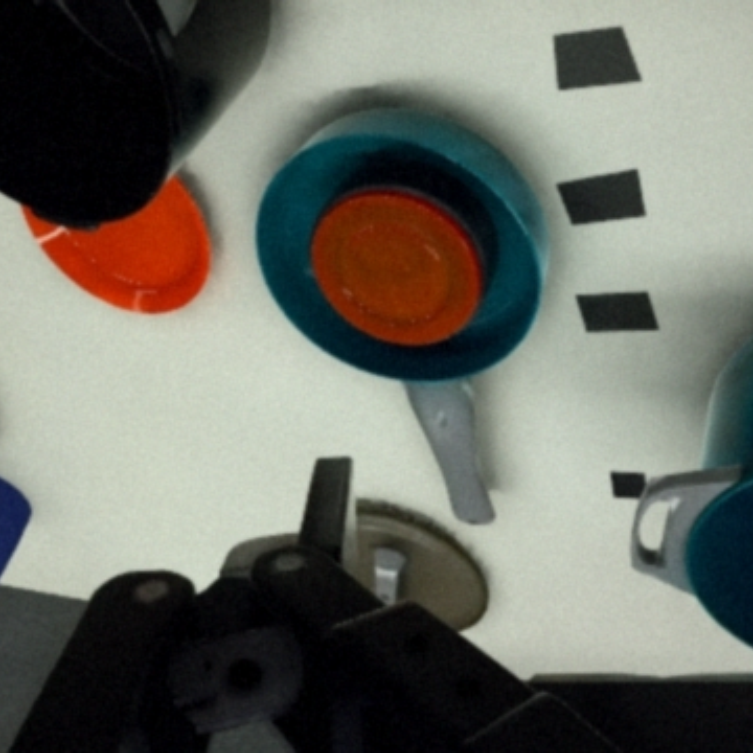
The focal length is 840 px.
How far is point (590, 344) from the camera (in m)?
0.342
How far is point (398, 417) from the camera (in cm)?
41.2
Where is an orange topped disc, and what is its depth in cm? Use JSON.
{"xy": [419, 256], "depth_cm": 31.3}
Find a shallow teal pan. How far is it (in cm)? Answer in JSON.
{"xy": [448, 429], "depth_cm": 37.2}
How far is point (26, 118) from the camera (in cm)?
31.2
